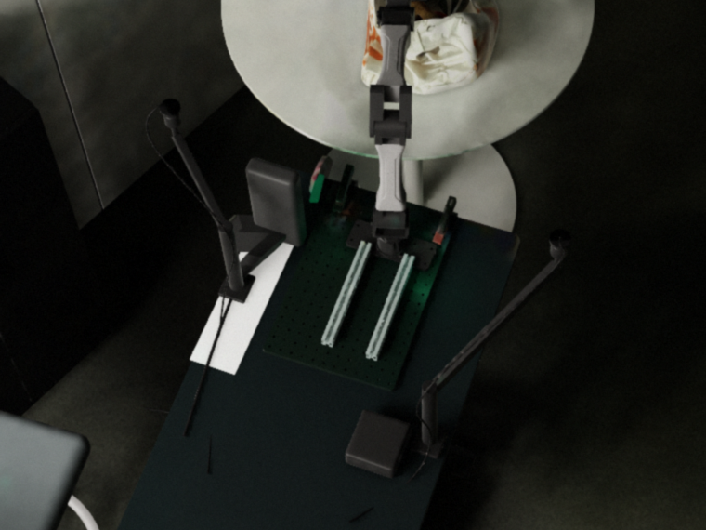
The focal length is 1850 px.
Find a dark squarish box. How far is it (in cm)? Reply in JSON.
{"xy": [374, 439], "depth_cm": 394.7}
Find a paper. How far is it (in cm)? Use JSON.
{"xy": [227, 347], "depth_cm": 411.0}
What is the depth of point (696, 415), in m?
5.097
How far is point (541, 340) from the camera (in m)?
5.210
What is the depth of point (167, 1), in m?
5.012
